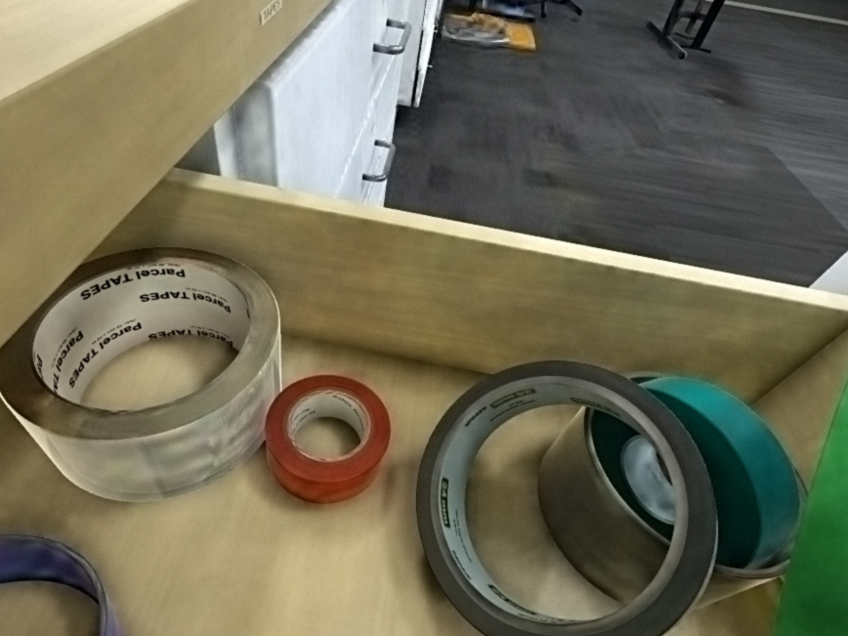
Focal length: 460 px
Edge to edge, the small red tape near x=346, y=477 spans 5.1 cm.
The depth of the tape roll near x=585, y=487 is 17.0 cm.
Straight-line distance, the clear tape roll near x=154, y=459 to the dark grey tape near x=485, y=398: 12.2 cm.
